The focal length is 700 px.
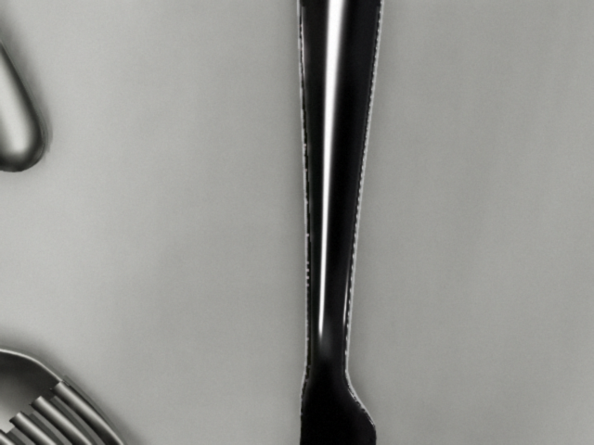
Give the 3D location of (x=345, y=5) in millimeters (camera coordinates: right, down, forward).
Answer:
(9, -39, 124)

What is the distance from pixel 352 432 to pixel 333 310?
0.03 metres

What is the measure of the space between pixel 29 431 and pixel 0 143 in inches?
2.66

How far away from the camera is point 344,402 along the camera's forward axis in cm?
15.2

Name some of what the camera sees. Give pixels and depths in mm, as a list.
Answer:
- silver knife [346, 81]: 128 mm

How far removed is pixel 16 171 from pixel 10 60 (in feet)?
0.07

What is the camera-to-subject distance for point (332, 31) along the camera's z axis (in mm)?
126

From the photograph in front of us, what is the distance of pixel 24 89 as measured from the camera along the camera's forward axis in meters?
0.13

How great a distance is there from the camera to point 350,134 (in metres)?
0.13

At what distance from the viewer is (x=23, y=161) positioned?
13.8 centimetres

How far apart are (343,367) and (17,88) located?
86 millimetres

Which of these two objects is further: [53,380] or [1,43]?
[53,380]

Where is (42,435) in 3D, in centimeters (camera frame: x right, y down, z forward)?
(-5.8, 4.9, 16.0)

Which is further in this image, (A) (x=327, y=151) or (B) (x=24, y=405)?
(B) (x=24, y=405)

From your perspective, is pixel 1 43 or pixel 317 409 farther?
pixel 317 409

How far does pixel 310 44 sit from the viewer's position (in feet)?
0.42

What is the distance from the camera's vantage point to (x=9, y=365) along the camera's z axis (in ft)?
0.50

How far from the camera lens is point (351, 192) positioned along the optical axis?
0.445ft
